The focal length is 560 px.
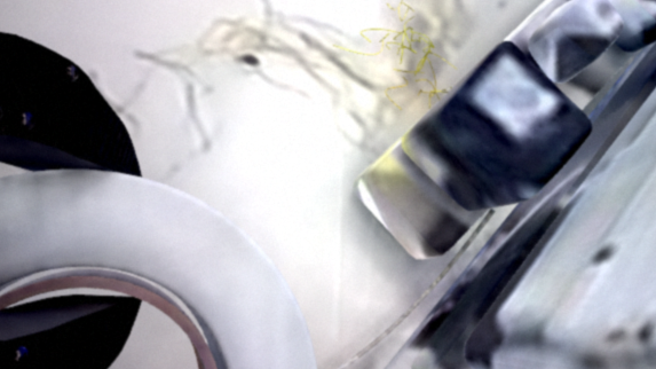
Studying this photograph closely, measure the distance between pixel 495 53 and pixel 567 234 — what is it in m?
0.09

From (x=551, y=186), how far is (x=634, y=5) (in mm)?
108

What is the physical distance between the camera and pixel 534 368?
215 millimetres

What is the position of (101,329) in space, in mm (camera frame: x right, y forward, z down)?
(-62, 153, 40)

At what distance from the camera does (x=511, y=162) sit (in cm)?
24.5

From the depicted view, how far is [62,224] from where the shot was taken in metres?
0.16

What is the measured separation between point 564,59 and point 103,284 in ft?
0.84

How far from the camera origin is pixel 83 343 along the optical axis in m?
0.14

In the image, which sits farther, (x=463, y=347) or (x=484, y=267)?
(x=484, y=267)

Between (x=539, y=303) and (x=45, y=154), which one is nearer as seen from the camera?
(x=45, y=154)

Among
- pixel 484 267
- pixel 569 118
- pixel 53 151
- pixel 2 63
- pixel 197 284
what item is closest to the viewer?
pixel 2 63

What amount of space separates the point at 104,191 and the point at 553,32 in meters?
0.24

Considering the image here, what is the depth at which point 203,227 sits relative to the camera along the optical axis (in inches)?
6.65

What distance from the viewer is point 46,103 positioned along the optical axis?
13.1cm

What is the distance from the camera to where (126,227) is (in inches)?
6.37

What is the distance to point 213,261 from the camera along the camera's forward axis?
169mm

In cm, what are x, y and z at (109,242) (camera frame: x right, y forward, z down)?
(-6.3, 16.0, 1.7)
